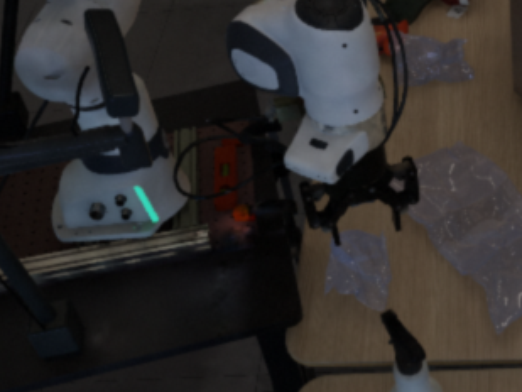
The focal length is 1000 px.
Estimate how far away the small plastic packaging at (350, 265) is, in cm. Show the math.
True size ≈ 9.5 cm
Endpoints: (328, 262), (389, 271)
Size in pixels = √((389 − 328)² + (271 − 262)²) = 62 px
Distance = focal length × true size ÷ size in pixels = 1000 × 9.5 ÷ 62 = 153.2 cm
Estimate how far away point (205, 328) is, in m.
1.486
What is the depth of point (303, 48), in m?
1.023
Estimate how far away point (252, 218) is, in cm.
160.7
